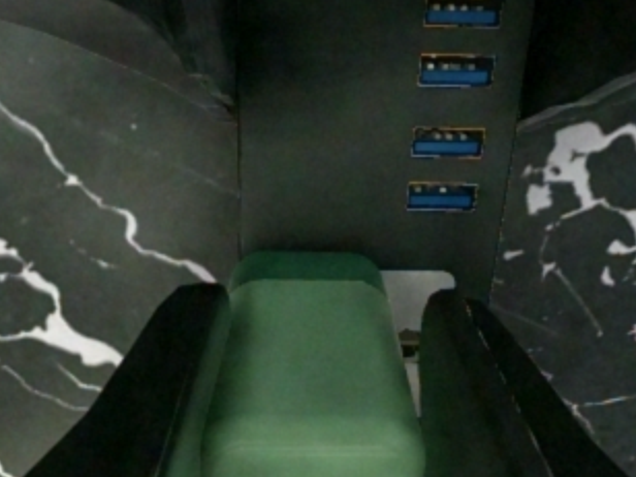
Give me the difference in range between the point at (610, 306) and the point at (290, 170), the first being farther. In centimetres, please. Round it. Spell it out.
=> six centimetres
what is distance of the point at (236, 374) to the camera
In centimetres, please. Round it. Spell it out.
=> seven centimetres
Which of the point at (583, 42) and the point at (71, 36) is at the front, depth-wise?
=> the point at (71, 36)
